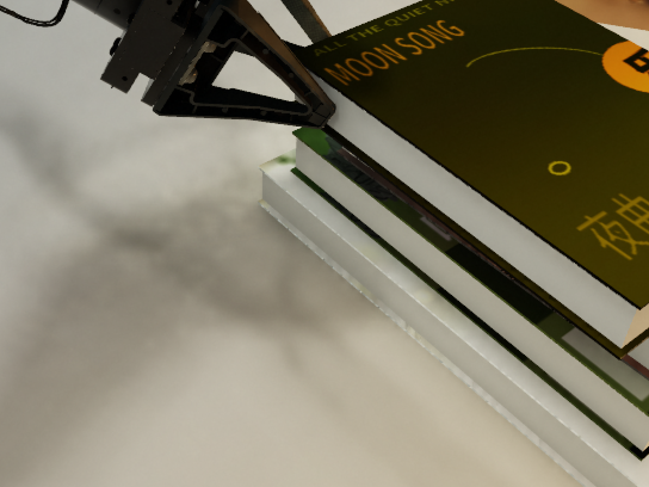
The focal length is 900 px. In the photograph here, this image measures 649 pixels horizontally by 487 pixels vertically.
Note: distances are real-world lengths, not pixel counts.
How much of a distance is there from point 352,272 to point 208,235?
0.306ft

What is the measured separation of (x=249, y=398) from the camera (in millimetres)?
467

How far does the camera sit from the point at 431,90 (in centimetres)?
43.0

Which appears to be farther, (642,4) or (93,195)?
(642,4)

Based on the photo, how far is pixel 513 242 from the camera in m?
0.378

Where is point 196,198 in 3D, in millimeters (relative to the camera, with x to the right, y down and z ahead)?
(-81, -28, 575)

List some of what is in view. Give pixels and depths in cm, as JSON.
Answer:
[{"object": "white book", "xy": [580, 435], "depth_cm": 42.5}, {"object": "dark covered book", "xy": [434, 93], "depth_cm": 42.8}]

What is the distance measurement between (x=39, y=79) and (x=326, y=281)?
0.279m

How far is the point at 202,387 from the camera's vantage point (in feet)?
1.543

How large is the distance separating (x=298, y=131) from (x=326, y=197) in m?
0.042

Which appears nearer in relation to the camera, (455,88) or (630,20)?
(455,88)

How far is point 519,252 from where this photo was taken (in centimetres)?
37.7

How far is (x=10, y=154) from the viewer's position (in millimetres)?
596

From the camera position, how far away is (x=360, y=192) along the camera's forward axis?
0.506 m

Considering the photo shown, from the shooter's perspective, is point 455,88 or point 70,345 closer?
point 455,88

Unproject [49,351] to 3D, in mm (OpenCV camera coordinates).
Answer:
(-146, 57, 482)

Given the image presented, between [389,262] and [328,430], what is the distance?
101mm

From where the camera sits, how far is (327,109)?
43.5cm
